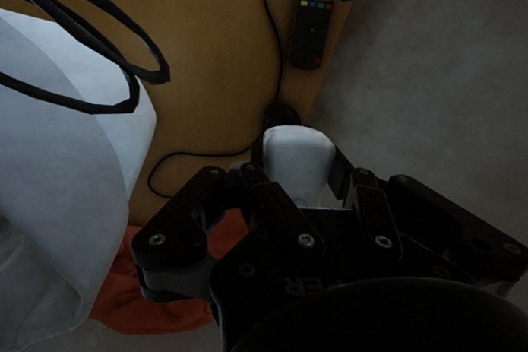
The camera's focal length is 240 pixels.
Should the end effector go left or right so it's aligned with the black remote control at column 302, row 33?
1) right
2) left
1)

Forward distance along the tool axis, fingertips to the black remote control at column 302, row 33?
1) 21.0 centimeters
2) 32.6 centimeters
1)

